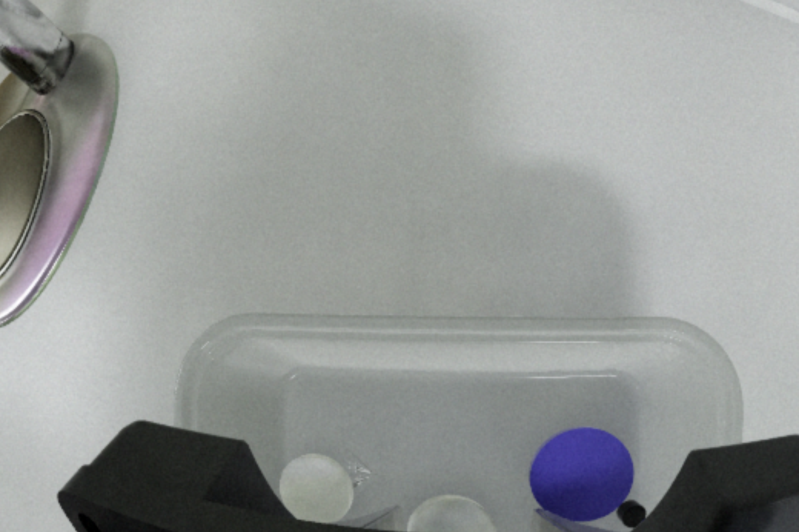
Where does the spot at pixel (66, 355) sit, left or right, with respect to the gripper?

left

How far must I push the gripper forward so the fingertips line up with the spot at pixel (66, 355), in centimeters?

4 centimeters

